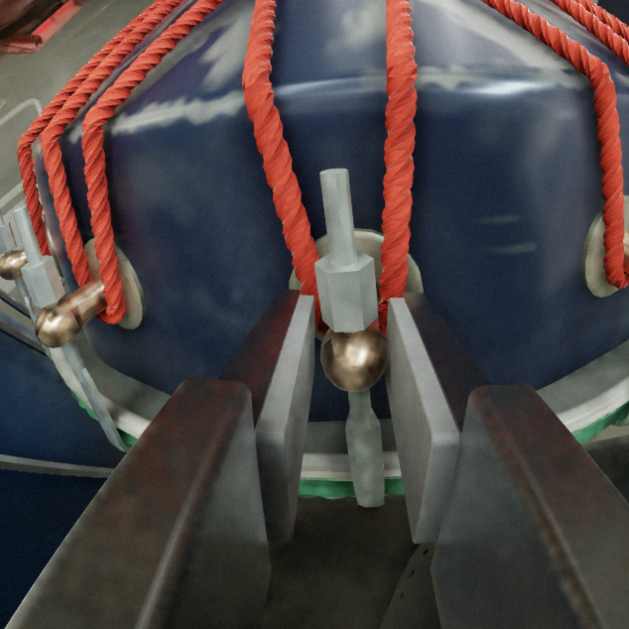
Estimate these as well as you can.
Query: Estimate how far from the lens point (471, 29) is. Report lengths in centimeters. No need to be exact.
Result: 9 centimeters
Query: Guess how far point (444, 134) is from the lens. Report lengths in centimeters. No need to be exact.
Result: 8 centimeters
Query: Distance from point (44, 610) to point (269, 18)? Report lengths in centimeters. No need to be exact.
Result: 12 centimeters
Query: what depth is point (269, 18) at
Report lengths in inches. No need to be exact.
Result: 4 inches
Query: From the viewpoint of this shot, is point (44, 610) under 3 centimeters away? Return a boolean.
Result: true
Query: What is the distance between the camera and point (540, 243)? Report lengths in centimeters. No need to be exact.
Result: 9 centimeters
